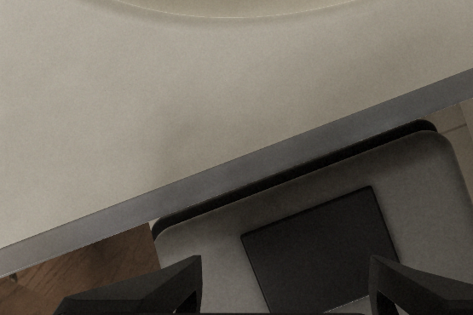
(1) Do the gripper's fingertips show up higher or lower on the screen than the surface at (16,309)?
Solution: higher
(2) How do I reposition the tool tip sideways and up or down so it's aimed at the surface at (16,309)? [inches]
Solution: 5.8 left, 3.1 down
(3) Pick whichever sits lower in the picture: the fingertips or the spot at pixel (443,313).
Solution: the spot at pixel (443,313)
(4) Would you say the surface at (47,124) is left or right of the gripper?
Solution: left
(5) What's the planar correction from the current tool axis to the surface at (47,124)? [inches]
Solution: 3.3 left, 2.0 up
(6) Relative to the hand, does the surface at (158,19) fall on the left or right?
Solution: left
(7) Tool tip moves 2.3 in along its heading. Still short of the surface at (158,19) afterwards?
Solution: no
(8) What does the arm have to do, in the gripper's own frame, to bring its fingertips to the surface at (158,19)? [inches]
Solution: 1.8 left, 3.4 up, 0.9 forward
